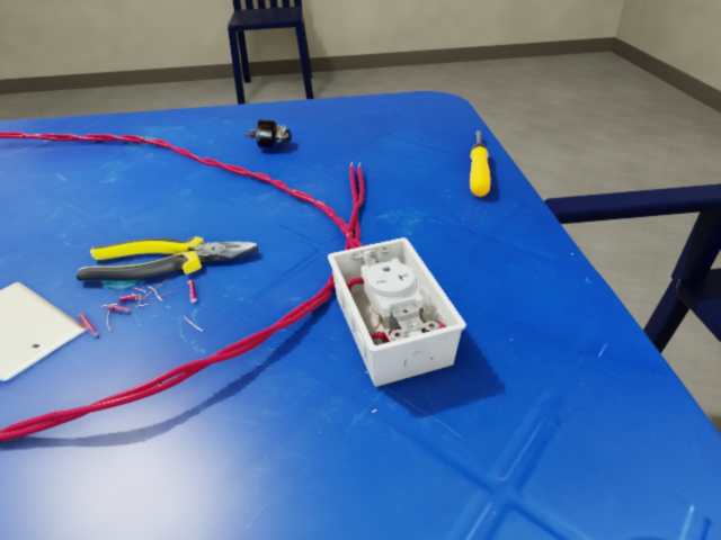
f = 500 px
For the log: distance between the black plug at 270,133 and the red twisted wires at 288,320? Tell me briefly.
Answer:
34.2 centimeters
Estimate the distance from the camera to the spot at pixel 201,484. Tell me briefly.
Answer:
I'd estimate 30.3 centimeters.
I need to know if the white socket at 399,288 is closer than 70 centimeters to the camera. Yes or no?
Answer:
yes
Depth of the red twisted wires at 288,320 from the viewer? Tell me briefly.
Answer:
About 39.0 centimeters.
Please report the distance between the lens and the black plug at 270,133. Tell me briefly.
Answer:
The black plug at 270,133 sits about 64.8 centimeters away.
Which sits further from the lens, the yellow handled screwdriver at 481,172 or the spot at pixel 702,378? Tell me briefly.
Answer:
My answer is the spot at pixel 702,378.
Distance of the white socket at 399,288 relative to the yellow handled screwdriver at 481,172? Tell me briefly.
Answer:
About 25.3 centimeters, straight-line.
